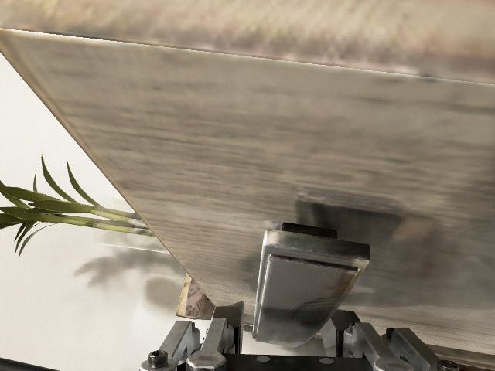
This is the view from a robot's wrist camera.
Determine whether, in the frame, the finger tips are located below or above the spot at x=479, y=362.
In the frame, the finger tips are above the spot at x=479, y=362.
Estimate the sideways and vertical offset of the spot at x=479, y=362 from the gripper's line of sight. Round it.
17 cm to the right and 8 cm down, roughly.
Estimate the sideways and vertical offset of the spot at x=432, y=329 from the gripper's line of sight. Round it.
9 cm to the right and 2 cm down, roughly.
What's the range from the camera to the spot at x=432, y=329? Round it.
Estimated at 25 cm.
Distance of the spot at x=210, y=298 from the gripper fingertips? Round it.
roughly 8 cm
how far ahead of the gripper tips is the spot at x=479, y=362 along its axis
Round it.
The spot at x=479, y=362 is 12 cm ahead.
